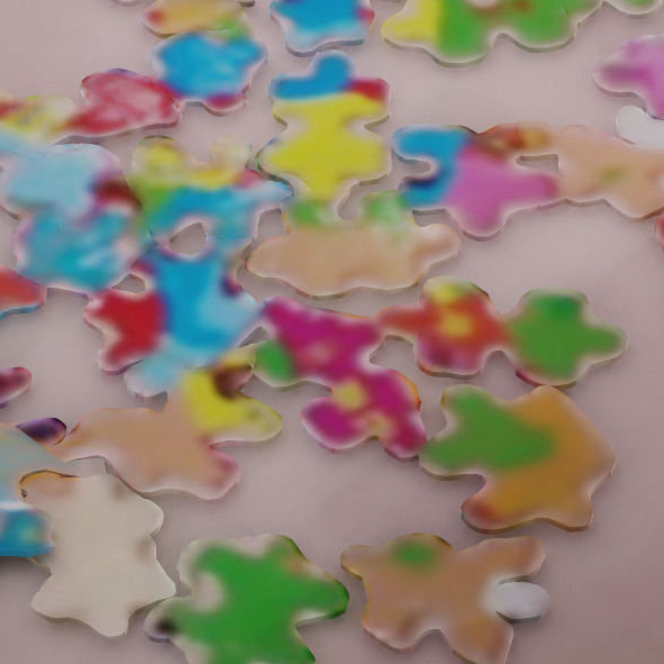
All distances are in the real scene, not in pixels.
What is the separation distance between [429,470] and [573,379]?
0.031 meters

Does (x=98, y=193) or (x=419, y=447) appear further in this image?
(x=98, y=193)

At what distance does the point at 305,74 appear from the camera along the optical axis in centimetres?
49.0

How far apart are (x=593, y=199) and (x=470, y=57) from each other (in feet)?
0.147

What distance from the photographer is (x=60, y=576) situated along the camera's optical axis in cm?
40.5

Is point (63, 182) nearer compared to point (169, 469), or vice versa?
point (169, 469)

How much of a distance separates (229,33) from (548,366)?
0.344ft

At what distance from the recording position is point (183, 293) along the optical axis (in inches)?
17.67

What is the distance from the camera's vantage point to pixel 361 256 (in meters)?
0.455

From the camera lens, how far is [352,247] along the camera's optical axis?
0.456 metres

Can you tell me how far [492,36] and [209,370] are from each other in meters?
0.101

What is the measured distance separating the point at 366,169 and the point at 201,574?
3.83 inches

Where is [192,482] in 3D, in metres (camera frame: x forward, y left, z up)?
(0.418, 0.022, -0.024)

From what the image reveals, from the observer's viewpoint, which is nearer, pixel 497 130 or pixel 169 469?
pixel 169 469

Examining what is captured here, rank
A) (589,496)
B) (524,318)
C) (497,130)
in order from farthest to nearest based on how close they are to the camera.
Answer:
(497,130), (524,318), (589,496)

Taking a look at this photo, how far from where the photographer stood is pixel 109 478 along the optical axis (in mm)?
419

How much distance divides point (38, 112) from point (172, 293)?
5.5 centimetres

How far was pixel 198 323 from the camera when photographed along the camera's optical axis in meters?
0.444

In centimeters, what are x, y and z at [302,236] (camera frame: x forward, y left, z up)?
(45.9, 0.5, 1.7)

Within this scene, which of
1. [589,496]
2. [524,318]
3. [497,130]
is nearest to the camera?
[589,496]

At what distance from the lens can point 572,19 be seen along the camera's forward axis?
1.641ft

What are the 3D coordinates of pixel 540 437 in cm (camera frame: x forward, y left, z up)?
(42.4, -3.4, -1.7)

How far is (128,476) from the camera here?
0.419 metres
